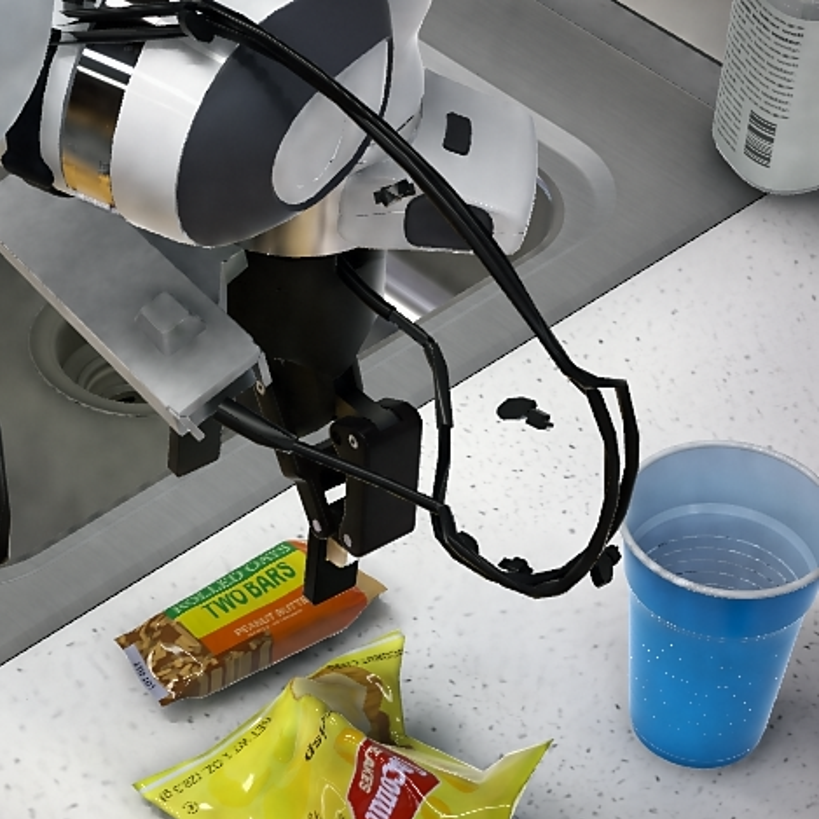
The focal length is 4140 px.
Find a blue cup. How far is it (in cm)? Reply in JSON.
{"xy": [734, 587], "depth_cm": 174.1}
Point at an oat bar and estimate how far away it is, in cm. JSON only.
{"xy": [168, 653], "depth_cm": 173.9}
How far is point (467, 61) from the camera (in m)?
2.093
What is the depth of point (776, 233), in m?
2.007
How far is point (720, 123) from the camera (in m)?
2.033
